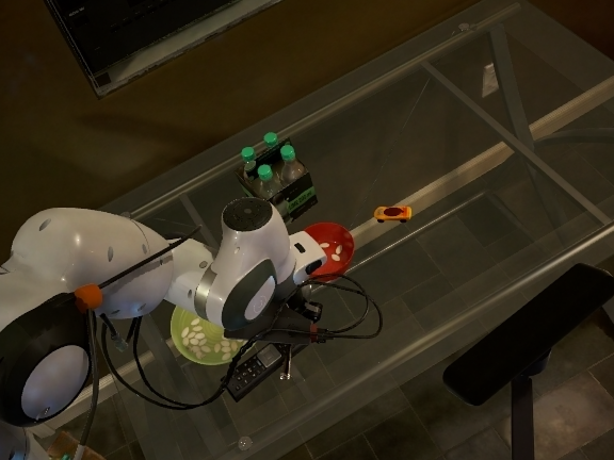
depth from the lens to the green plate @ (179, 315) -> Approximately 1.34 m.
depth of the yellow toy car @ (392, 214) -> Approximately 1.37 m.
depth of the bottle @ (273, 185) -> Approximately 1.33 m.
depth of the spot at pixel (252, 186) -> Approximately 1.39 m.
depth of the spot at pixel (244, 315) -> Approximately 0.93 m.
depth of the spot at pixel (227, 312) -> Approximately 0.91 m.
